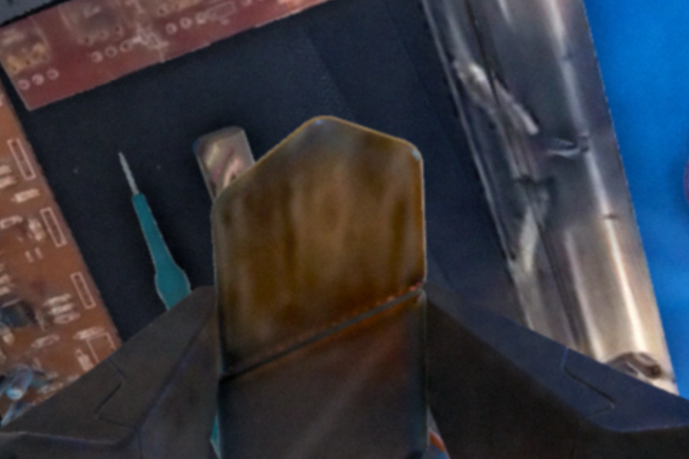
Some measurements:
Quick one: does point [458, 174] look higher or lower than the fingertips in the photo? higher
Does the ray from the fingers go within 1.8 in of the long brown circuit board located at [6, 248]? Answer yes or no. no
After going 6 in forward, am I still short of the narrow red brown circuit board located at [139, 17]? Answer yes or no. no
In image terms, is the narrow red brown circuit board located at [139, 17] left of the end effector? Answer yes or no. yes
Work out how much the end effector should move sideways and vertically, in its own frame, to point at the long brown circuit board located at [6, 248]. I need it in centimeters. left 10 cm, down 2 cm
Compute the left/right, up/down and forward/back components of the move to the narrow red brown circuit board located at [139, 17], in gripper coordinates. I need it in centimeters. left 5 cm, up 5 cm, forward 9 cm
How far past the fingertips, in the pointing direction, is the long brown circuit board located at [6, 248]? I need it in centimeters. 8 cm
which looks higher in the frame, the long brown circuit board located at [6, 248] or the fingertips the long brown circuit board located at [6, 248]
